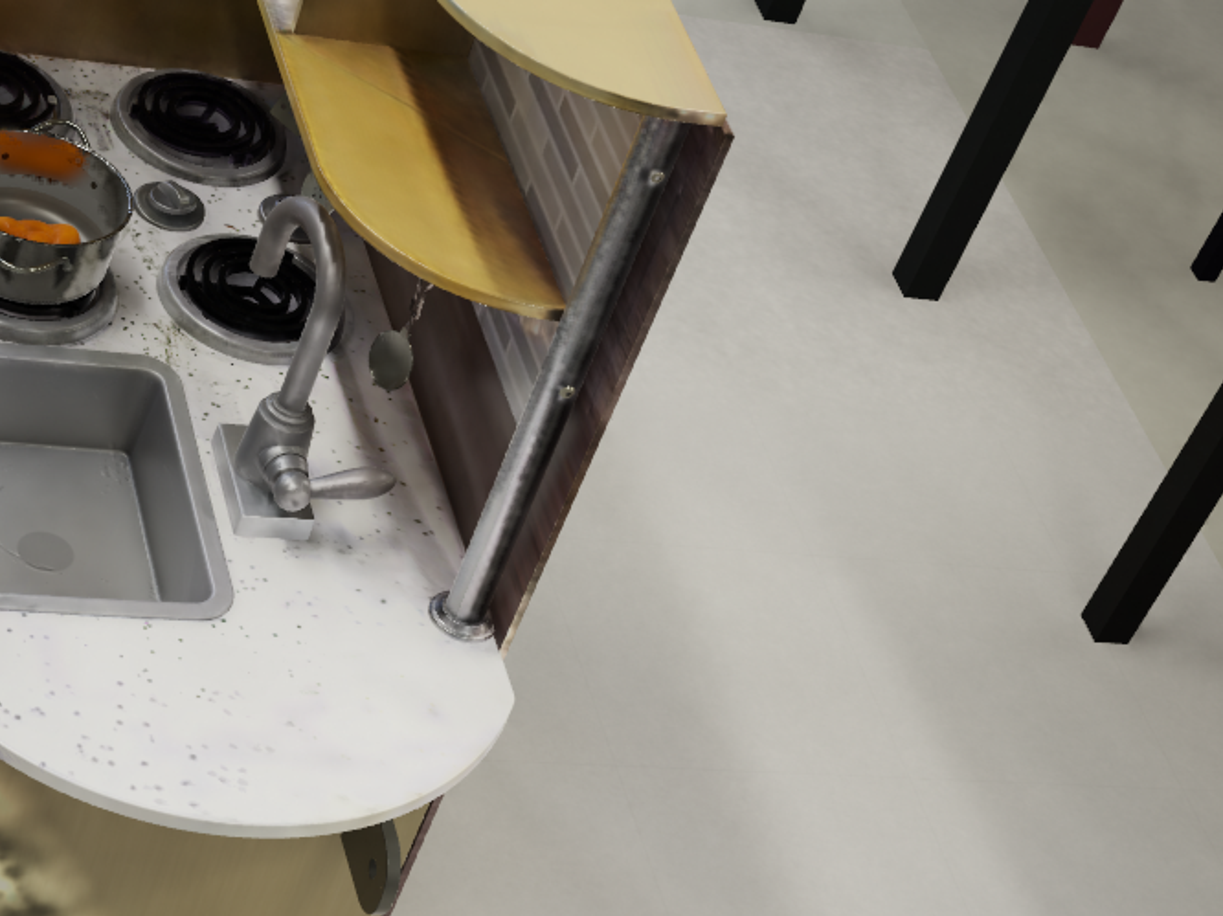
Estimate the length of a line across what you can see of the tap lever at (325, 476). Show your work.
Actual size: about 7.5 cm
Endpoints: (268, 486), (383, 468)
Apparent size = sqrt((383 - 268)^2 + (486 - 468)^2) = 116 px
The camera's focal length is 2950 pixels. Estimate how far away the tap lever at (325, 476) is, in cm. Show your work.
Distance from the camera = focal length * actual size / apparent size = 2950 * 7.5 / 116 = 190.7 cm
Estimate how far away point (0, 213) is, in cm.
204.2
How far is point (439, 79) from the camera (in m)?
1.90
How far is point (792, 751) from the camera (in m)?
2.77
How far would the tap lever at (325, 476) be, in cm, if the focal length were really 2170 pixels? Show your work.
Distance from the camera = focal length * actual size / apparent size = 2170 * 7.5 / 116 = 140.3 cm
